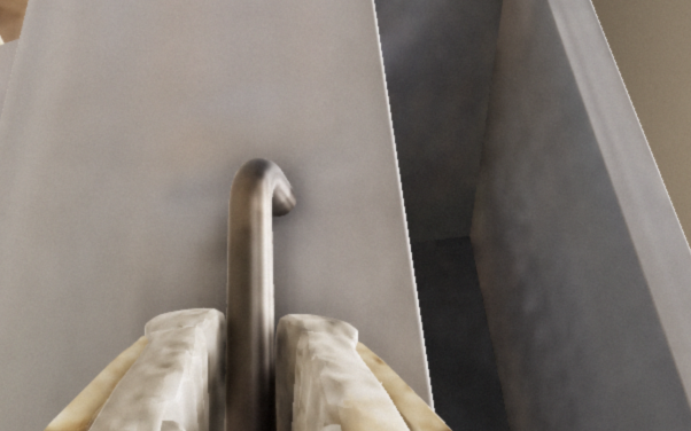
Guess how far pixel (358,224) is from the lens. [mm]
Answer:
133 millimetres
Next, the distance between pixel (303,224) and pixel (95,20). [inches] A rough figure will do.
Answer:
5 inches
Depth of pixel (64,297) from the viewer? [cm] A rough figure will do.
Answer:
14 centimetres
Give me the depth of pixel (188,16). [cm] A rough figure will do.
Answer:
17 centimetres
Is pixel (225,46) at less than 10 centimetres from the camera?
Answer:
nope
